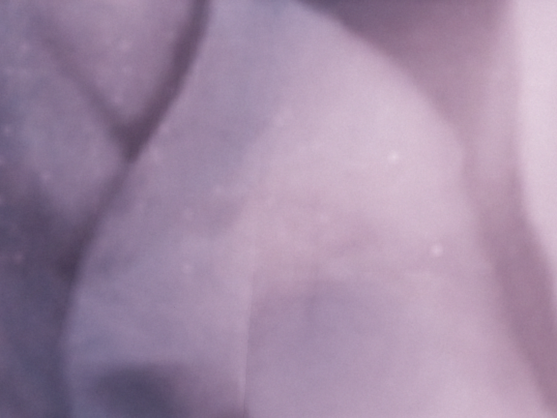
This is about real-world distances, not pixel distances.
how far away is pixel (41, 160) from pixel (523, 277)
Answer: Around 0.075 m, point to point.
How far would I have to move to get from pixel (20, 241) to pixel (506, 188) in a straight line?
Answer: 0.074 m or so.
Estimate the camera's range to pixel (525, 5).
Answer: Roughly 0.099 m.
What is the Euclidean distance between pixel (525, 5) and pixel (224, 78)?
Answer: It's about 0.044 m.
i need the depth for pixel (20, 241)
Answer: It's roughly 0.100 m from the lens.
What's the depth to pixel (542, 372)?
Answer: Estimated at 0.106 m.
